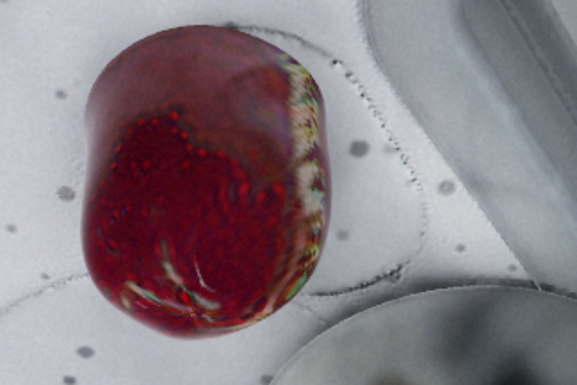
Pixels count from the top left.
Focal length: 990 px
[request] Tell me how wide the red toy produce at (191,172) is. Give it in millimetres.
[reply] That'd be about 37 millimetres.
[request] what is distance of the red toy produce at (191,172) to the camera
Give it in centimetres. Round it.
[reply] Maybe 14 centimetres.
